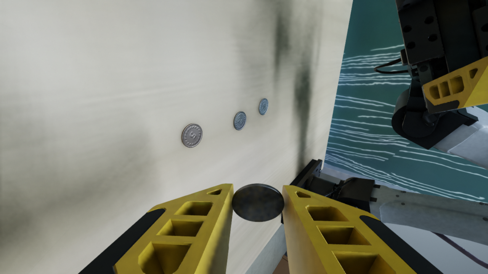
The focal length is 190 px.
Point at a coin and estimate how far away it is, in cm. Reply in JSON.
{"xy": [264, 206], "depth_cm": 8.9}
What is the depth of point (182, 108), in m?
0.17
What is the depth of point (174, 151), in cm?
17.8
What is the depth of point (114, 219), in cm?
14.9
